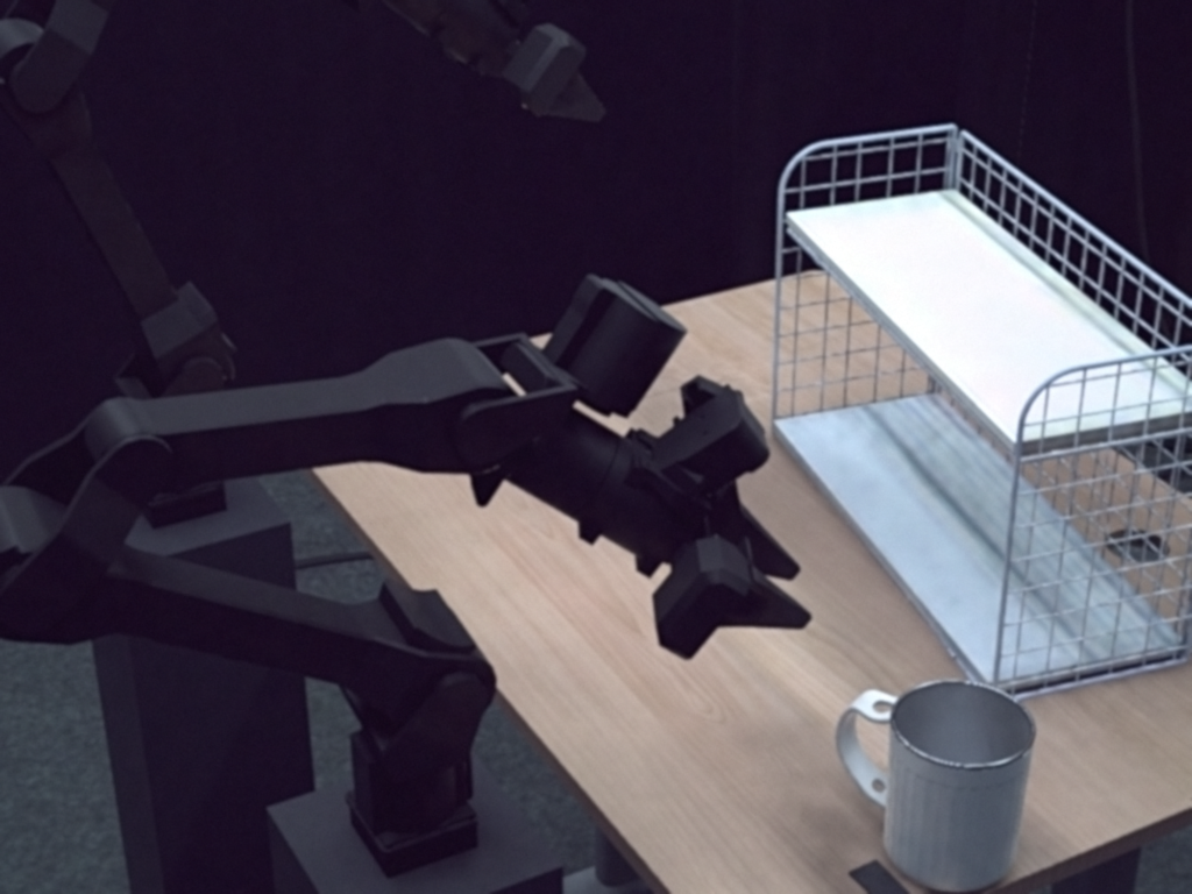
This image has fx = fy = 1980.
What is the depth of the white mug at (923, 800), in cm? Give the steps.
Real span ≈ 12.1 cm
Endpoints: (911, 878), (944, 680)
Span in pixels = √((944 − 911)² + (878 − 680)²) = 201 px
Distance from the camera = focal length × real span / span in pixels = 1980 × 12.1 / 201 = 119.2 cm
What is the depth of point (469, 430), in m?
1.072
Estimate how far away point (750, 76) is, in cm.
304.9
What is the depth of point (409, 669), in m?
1.136
